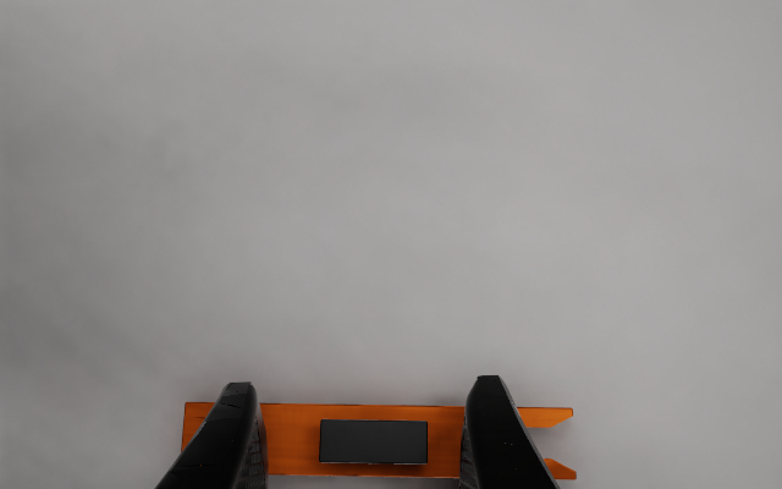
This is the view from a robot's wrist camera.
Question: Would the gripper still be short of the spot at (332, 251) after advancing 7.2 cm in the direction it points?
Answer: no

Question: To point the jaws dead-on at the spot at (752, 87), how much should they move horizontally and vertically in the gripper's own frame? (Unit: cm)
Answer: right 8.3 cm, then up 3.9 cm

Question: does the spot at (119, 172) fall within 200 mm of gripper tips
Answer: yes

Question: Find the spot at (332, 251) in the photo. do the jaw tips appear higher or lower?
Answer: lower

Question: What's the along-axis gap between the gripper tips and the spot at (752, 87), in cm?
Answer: 6.1 cm

